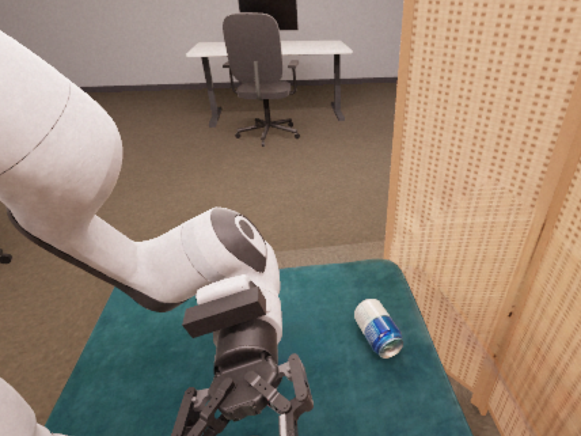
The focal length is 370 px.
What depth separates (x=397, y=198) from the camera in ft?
4.012

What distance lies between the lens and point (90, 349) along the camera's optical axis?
33.15 inches

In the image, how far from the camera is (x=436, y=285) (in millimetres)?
1232

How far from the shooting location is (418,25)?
92.6 centimetres

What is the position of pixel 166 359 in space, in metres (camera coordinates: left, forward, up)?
(0.240, 0.798, -0.285)

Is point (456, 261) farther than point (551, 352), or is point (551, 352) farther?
point (456, 261)

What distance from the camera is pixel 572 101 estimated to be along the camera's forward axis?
27.74 inches

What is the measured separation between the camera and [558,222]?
0.799 metres

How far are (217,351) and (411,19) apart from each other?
919 millimetres

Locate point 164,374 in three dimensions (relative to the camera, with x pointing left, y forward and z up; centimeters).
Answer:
(23.4, 76.9, -30.3)

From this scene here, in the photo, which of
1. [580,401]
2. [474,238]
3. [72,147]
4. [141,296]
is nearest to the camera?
[72,147]

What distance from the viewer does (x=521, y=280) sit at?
3.137 ft

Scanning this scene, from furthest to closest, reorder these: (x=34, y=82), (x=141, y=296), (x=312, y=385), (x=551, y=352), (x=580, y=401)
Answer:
(x=551, y=352) → (x=580, y=401) → (x=312, y=385) → (x=141, y=296) → (x=34, y=82)

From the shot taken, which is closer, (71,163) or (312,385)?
(71,163)

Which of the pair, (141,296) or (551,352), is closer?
(141,296)

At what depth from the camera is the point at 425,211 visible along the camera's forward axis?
3.753ft

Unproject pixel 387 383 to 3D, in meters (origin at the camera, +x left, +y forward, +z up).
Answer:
(-0.189, 0.687, -0.316)

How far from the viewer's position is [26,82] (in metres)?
0.296

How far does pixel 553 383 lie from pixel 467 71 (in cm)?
82.9

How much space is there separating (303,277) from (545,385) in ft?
2.319

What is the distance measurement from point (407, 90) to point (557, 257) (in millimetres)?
597

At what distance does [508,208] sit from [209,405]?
86.2 cm

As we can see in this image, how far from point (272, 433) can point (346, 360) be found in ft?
0.628
